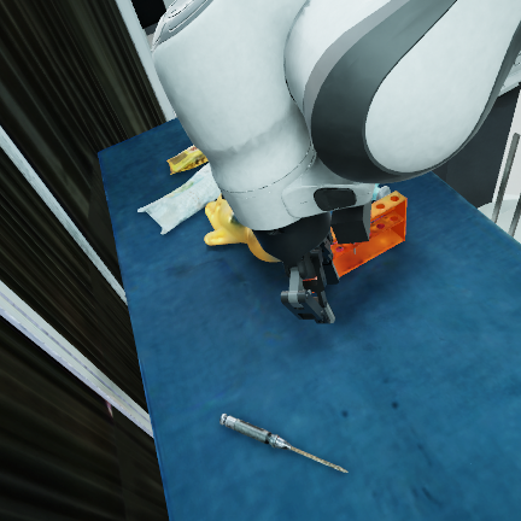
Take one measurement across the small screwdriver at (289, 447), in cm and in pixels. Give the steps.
True span ≈ 16.6 cm
Opposite edges: (220, 417), (346, 472)
Apparent span = √((346 − 220)² + (472 − 417)²) = 137 px
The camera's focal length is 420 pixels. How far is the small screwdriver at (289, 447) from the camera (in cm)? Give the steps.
Distance = focal length × true span / apparent span = 420 × 16.6 / 137 = 50.9 cm
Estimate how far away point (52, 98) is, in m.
1.031
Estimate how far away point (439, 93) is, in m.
0.203
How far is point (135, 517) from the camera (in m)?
0.708
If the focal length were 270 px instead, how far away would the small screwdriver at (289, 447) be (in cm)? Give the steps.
Distance = focal length × true span / apparent span = 270 × 16.6 / 137 = 32.7 cm
